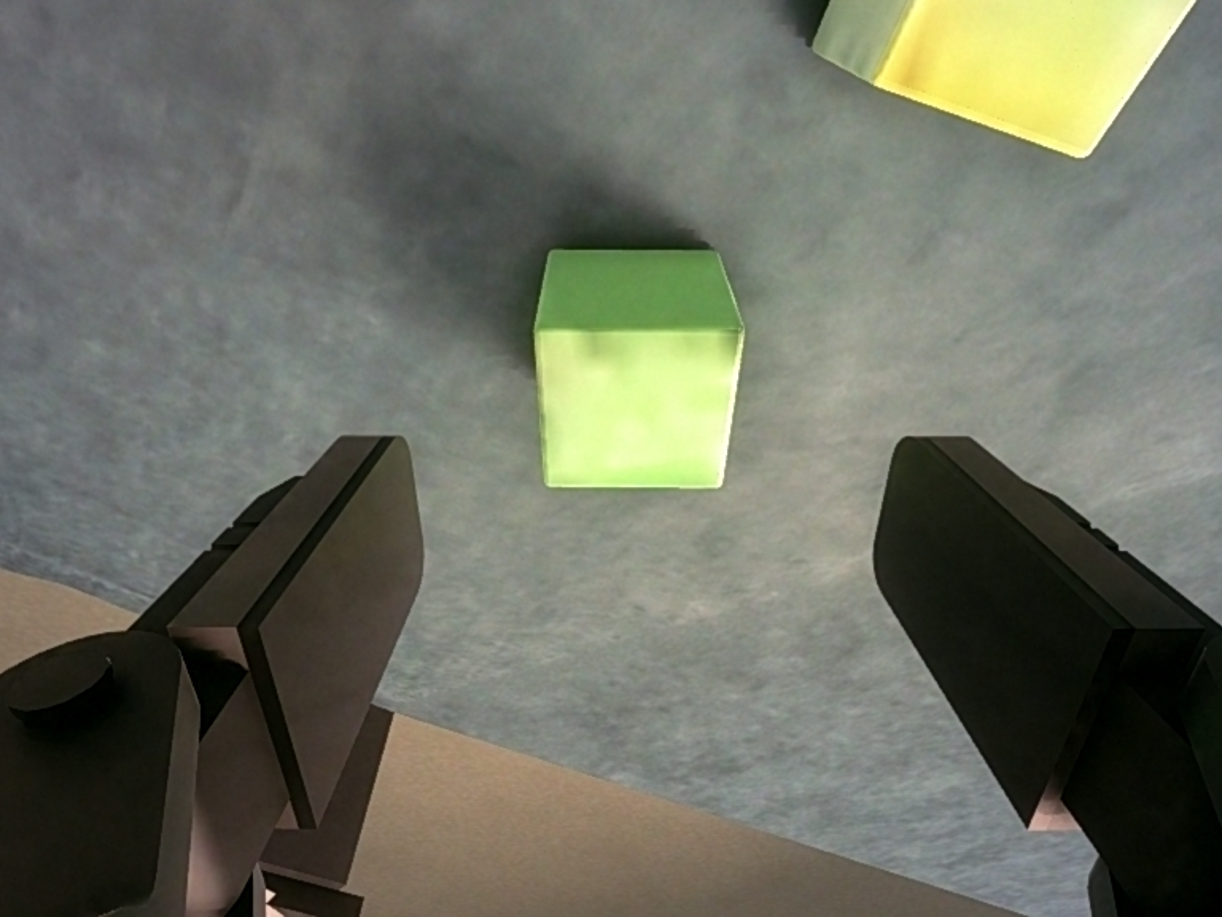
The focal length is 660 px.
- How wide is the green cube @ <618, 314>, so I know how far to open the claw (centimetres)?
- 3.5 centimeters.
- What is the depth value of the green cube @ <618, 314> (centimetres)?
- 11.2 centimeters.
